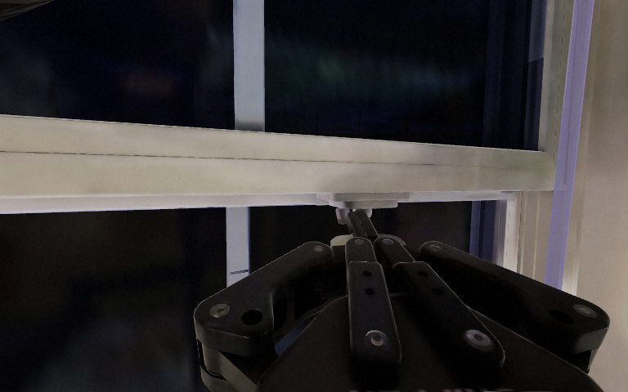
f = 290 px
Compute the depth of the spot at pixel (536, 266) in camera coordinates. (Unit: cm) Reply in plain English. The spot at pixel (536, 266) is at a depth of 29.0 cm.
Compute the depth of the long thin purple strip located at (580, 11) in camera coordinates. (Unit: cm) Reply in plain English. The long thin purple strip located at (580, 11) is at a depth of 15.3 cm.
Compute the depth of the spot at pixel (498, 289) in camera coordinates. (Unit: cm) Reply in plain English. The spot at pixel (498, 289) is at a depth of 10.2 cm.
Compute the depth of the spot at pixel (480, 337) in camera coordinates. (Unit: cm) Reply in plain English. The spot at pixel (480, 337) is at a depth of 7.2 cm.
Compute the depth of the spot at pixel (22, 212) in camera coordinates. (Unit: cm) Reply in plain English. The spot at pixel (22, 212) is at a depth of 14.7 cm.
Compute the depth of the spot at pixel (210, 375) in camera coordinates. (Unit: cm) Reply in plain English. The spot at pixel (210, 375) is at a depth of 8.5 cm.
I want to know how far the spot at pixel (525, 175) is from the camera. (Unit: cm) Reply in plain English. The depth of the spot at pixel (525, 175) is 23.6 cm.
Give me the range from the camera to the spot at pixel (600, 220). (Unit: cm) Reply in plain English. From the lens, the spot at pixel (600, 220) is about 26.3 cm away.
